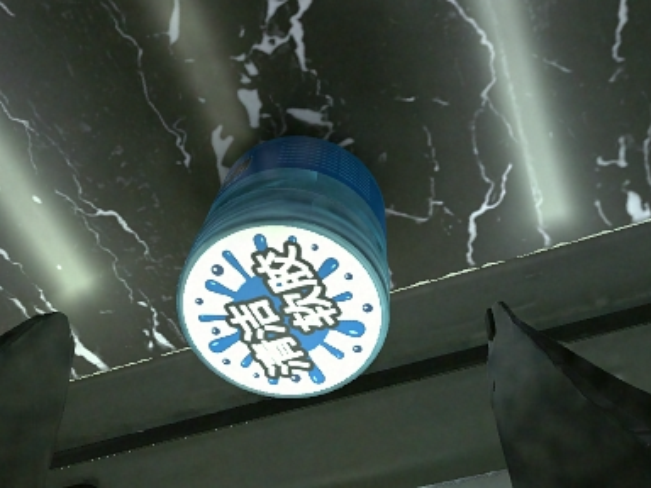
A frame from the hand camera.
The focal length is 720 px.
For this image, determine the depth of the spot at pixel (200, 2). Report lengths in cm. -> 23.9
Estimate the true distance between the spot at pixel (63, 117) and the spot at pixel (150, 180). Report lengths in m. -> 0.038
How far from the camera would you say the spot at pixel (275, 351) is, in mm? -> 214
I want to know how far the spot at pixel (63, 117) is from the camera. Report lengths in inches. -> 10.3
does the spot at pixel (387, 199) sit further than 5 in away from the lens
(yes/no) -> yes
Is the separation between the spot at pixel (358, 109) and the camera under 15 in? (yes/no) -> yes
